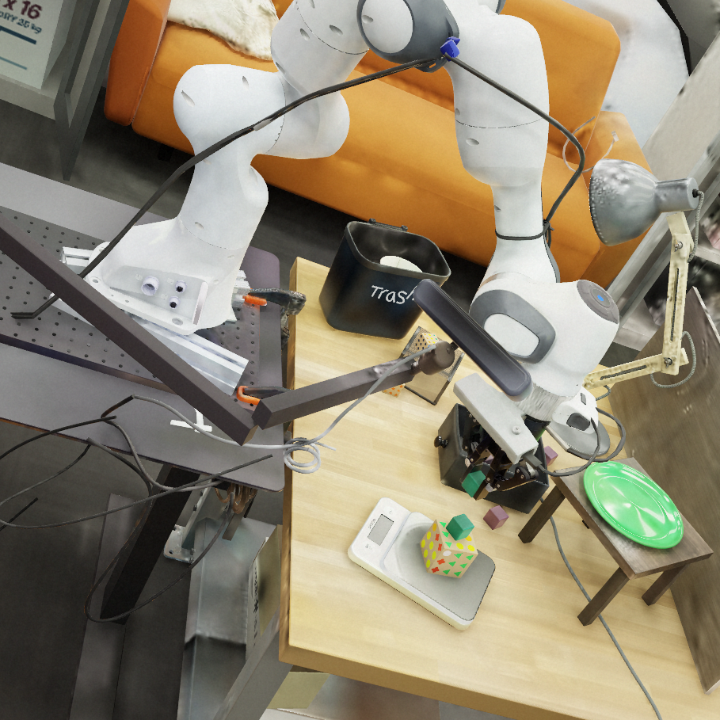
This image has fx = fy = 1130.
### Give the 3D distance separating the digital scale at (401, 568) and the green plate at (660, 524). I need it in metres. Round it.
approx. 0.4 metres

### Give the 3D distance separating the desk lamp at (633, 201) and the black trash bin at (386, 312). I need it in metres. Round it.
approx. 0.5 metres

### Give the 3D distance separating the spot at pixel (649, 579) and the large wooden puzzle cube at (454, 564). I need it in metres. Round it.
approx. 0.4 metres

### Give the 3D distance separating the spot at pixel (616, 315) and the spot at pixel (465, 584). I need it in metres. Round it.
approx. 0.5 metres

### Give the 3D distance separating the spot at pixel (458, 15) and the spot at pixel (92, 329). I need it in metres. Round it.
approx. 0.7 metres

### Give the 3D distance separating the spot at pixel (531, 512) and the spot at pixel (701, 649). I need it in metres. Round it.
approx. 0.3 metres

